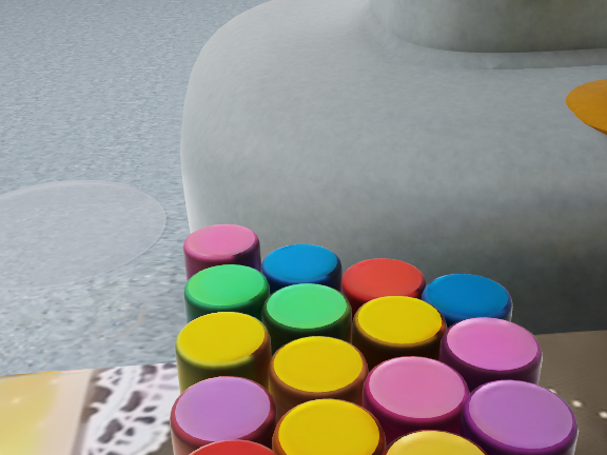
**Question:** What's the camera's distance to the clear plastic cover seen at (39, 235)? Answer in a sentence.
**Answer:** That's 862mm.

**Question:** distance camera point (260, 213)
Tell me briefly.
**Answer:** Estimated at 452mm.

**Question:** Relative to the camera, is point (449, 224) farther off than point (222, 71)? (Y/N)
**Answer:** N

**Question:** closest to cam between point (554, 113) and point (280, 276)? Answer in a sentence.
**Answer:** The nearer one is point (280, 276).

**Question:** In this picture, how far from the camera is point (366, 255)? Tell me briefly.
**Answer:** 420mm from the camera.

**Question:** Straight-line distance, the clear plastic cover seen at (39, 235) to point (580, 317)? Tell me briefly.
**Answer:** roughly 633mm

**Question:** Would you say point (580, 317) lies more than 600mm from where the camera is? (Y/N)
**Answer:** N

